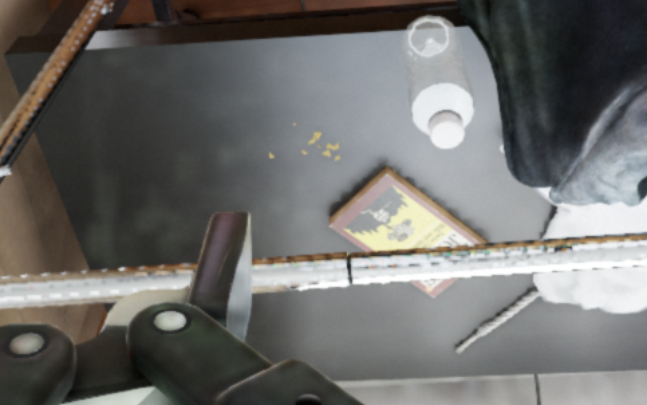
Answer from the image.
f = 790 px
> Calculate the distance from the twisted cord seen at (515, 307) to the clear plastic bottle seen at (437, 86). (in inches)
18.4 inches.
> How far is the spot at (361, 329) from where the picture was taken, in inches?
44.2 inches.
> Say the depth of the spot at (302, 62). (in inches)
34.5 inches.
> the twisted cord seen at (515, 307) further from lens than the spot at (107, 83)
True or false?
True.
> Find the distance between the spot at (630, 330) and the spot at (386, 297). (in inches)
13.6 inches.
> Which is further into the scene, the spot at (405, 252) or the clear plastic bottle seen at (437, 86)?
The clear plastic bottle seen at (437, 86).
